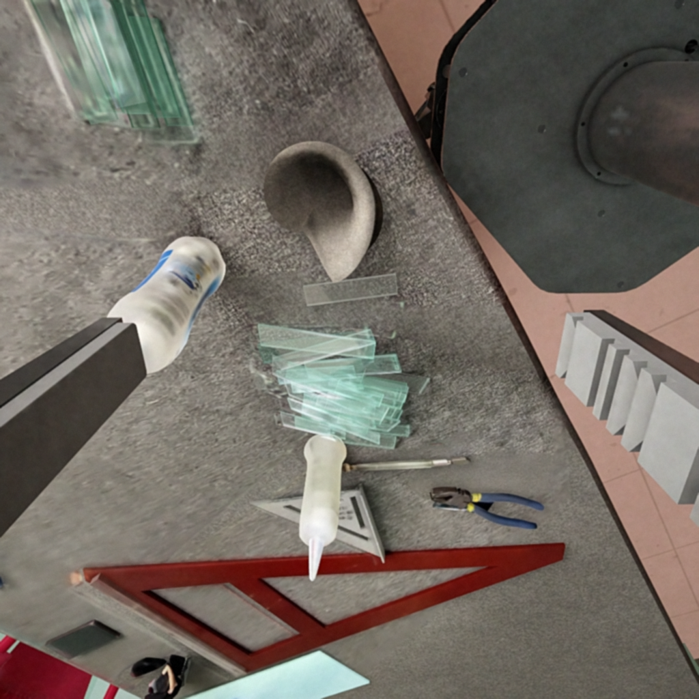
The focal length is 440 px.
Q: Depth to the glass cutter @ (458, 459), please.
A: Its depth is about 640 millimeters.
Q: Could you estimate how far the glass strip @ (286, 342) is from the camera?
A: 531 millimeters or so.
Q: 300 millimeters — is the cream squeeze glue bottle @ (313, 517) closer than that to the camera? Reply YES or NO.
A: NO
